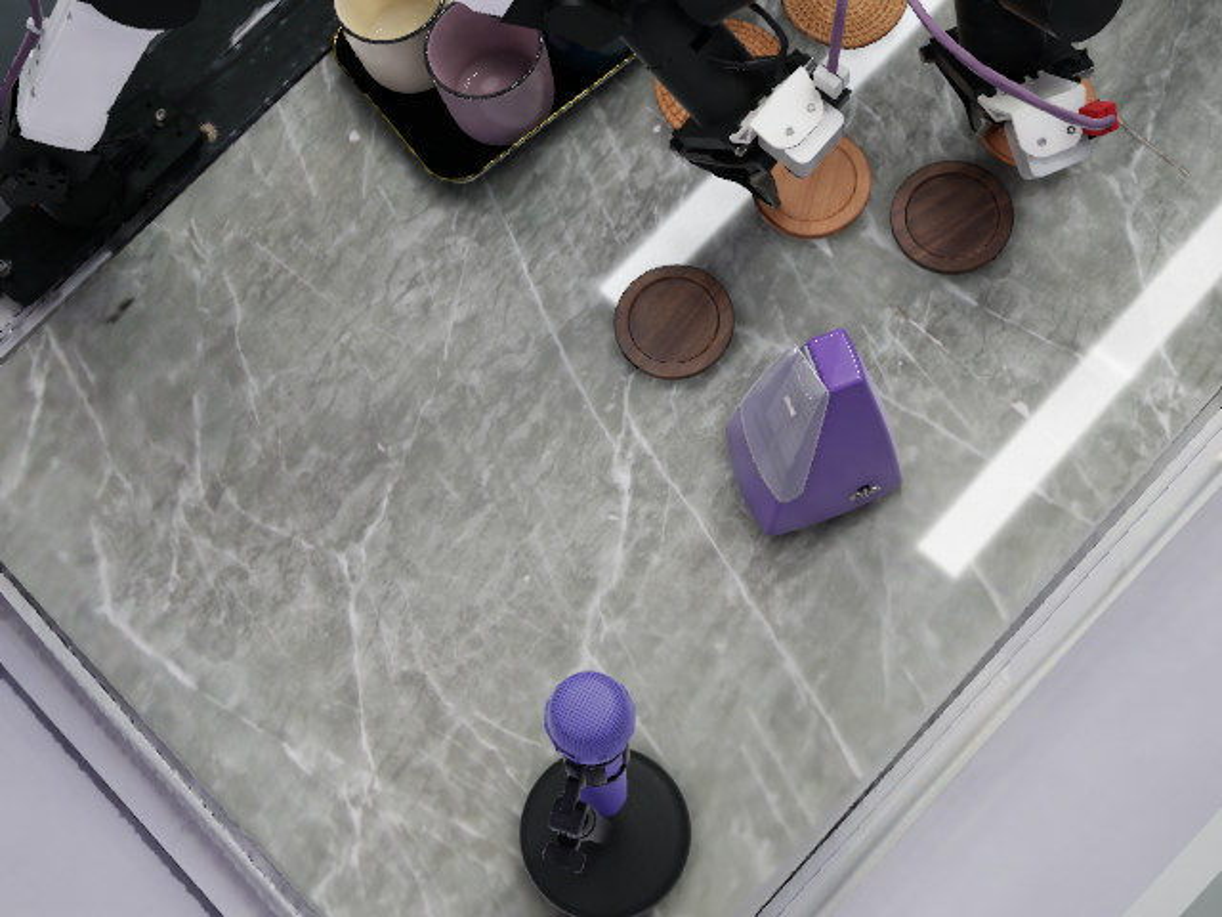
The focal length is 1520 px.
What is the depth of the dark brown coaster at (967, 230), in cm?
111.5
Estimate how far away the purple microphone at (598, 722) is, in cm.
84.4
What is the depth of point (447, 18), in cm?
115.3
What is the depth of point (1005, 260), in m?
1.135
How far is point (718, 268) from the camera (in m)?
1.161
